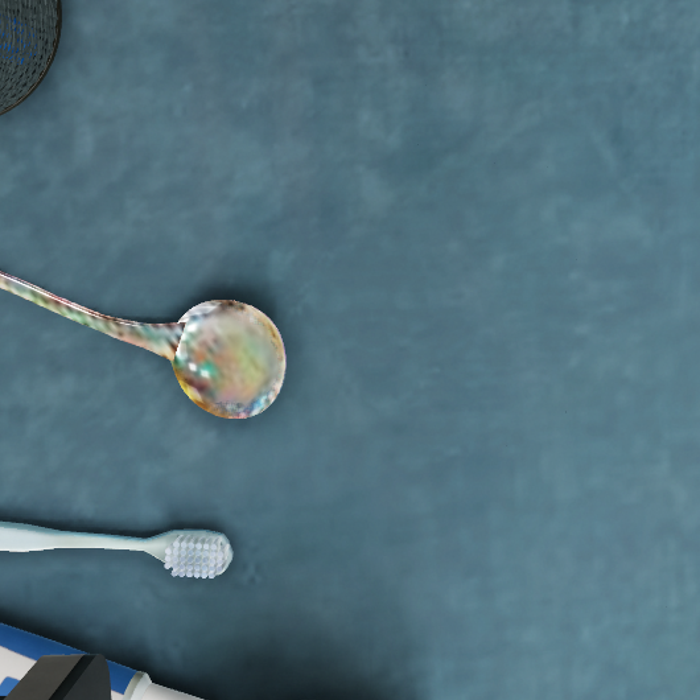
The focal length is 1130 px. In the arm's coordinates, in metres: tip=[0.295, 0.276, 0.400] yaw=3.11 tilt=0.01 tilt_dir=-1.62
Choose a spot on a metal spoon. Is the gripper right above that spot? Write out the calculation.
Metal spoon: pixel (223, 341)
Where the gripper would land: (452, 363)
Gap right in the picture ≈ -0.088 m
Gap up in the picture ≈ 0.011 m
Picture right, in the arm's axes = (cos(yaw), sin(yaw)) = (cos(3.11), sin(3.11)) = (-1.000, 0.032)
Picture up, in the arm's axes = (-sin(yaw), cos(yaw)) = (-0.032, -1.000)
Move = gap right × picture right + gap up × picture up = -0.088 × (-1.000, 0.032) + 0.011 × (-0.032, -1.000) = (0.088, -0.014) m
New position = tip + move = (0.295, 0.276) + (0.088, -0.014) = (0.383, 0.262) m
Length of the move = √(0.088² + (-0.014)²) = 0.089 m
Lined up (within 0.02 m)? 0.089 ≥ 0.02, so no
